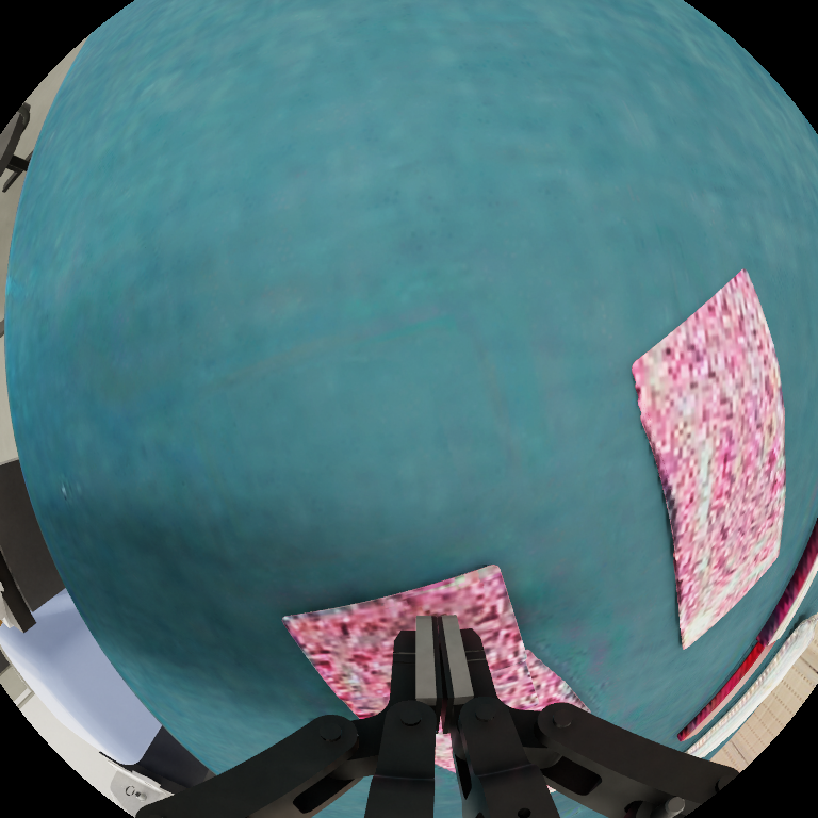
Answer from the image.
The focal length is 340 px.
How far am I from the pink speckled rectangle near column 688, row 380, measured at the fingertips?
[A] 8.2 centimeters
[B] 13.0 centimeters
[B] 13.0 centimeters
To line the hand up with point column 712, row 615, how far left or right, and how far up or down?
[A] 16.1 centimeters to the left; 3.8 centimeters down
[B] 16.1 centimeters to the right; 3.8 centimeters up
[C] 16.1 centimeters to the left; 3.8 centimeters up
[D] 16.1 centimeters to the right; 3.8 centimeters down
[D] 16.1 centimeters to the right; 3.8 centimeters down
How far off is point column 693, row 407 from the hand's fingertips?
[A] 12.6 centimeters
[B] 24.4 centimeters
[A] 12.6 centimeters
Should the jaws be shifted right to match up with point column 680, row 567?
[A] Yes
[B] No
[A] Yes
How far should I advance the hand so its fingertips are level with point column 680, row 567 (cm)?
1.1 centimeters
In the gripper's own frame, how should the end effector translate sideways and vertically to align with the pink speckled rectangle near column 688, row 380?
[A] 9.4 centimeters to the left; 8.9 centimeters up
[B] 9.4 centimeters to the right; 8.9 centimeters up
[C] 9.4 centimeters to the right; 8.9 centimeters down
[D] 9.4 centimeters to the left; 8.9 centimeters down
[B] 9.4 centimeters to the right; 8.9 centimeters up
